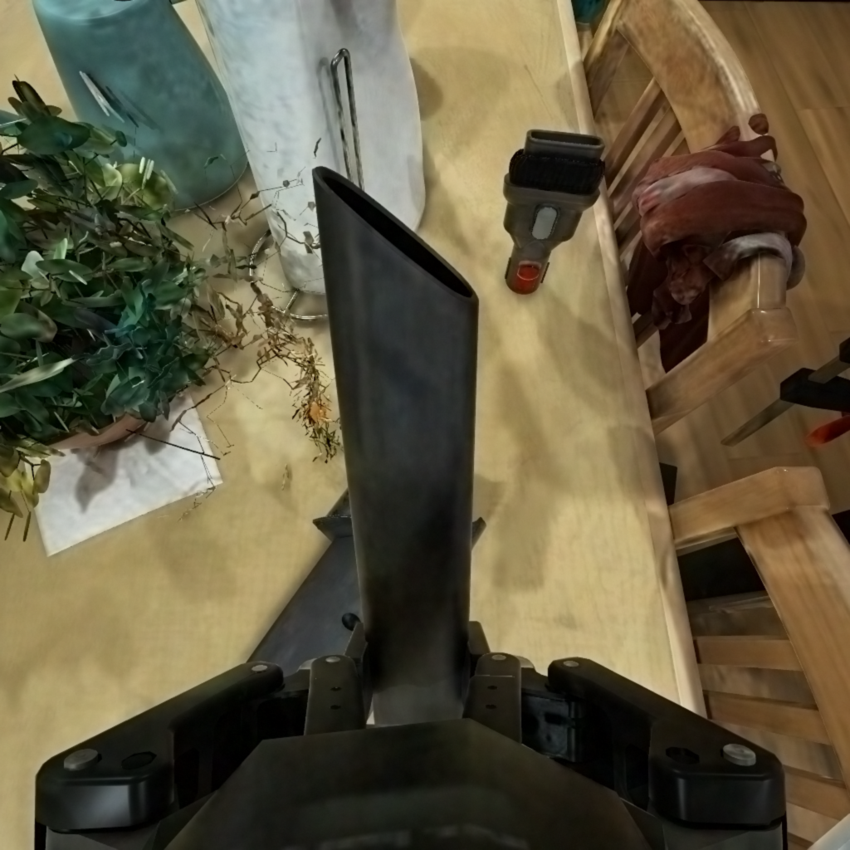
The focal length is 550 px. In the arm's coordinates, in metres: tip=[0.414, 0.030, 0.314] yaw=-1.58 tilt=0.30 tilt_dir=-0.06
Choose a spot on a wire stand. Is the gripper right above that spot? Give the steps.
Wire stand: pixel (336, 61)
Spot straight below the gripper: (416, 645)
Gap right in the image ≈ -0.048 m
Gap up in the image ≈ 0.312 m
Image right, in the arm's axes = (cos(yaw), sin(yaw)) = (cos(-1.58), sin(-1.58)) = (-0.009, -1.000)
Image up, in the arm's axes = (-sin(yaw), cos(yaw)) = (1.000, -0.009)
Move = gap right × image right + gap up × image up = -0.048 × (-0.009, -1.000) + 0.312 × (1.000, -0.009) = (0.312, 0.045) m
Target = tip + move = (0.414, 0.030) + (0.312, 0.045) = (0.726, 0.075) m
Distance to move = √(0.312² + 0.045²) = 0.315 m
Lined up (within 0.02 m)? 0.315 ≥ 0.02, so no
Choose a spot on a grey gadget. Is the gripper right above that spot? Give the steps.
Grey gadget: pixel (550, 192)
Spot straight below the gripper: (416, 645)
Gap right in the image ≈ 0.096 m
Gap up in the image ≈ 0.313 m
Image right, in the arm's axes = (cos(yaw), sin(yaw)) = (cos(-1.58), sin(-1.58)) = (-0.009, -1.000)
Image up, in the arm's axes = (-sin(yaw), cos(yaw)) = (1.000, -0.009)
Move = gap right × image right + gap up × image up = 0.096 × (-0.009, -1.000) + 0.313 × (1.000, -0.009) = (0.312, -0.099) m
Target = tip + move = (0.414, 0.030) + (0.312, -0.099) = (0.726, -0.069) m
Distance to move = √(0.312² + (-0.099)²) = 0.327 m
Lined up (within 0.02 m)? 0.327 ≥ 0.02, so no
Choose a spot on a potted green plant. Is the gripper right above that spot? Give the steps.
Potted green plant: pixel (89, 335)
Spot straight below the gripper: (416, 645)
Gap right in the image ≈ -0.173 m
Gap up in the image ≈ 0.153 m
Image right, in the arm's axes = (cos(yaw), sin(yaw)) = (cos(-1.58), sin(-1.58)) = (-0.009, -1.000)
Image up, in the arm's axes = (-sin(yaw), cos(yaw)) = (1.000, -0.009)
Move = gap right × image right + gap up × image up = -0.173 × (-0.009, -1.000) + 0.153 × (1.000, -0.009) = (0.155, 0.172) m
Target = tip + move = (0.414, 0.030) + (0.155, 0.172) = (0.569, 0.202) m
Distance to move = √(0.155² + 0.172²) = 0.232 m
Lined up (within 0.02 m)? 0.232 ≥ 0.02, so no
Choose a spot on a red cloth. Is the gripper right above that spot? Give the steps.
Red cloth: pixel (749, 189)
Spot straight below the gripper: (416, 645)
Gap right in the image ≈ 0.258 m
Gap up in the image ≈ 0.334 m
Image right, in the arm's axes = (cos(yaw), sin(yaw)) = (cos(-1.58), sin(-1.58)) = (-0.009, -1.000)
Image up, in the arm's axes = (-sin(yaw), cos(yaw)) = (1.000, -0.009)
Move = gap right × image right + gap up × image up = 0.258 × (-0.009, -1.000) + 0.334 × (1.000, -0.009) = (0.332, -0.261) m
Target = tip + move = (0.414, 0.030) + (0.332, -0.261) = (0.746, -0.231) m
Distance to move = √(0.332² + (-0.261)²) = 0.422 m
Lined up (within 0.02 m)? 0.422 ≥ 0.02, so no
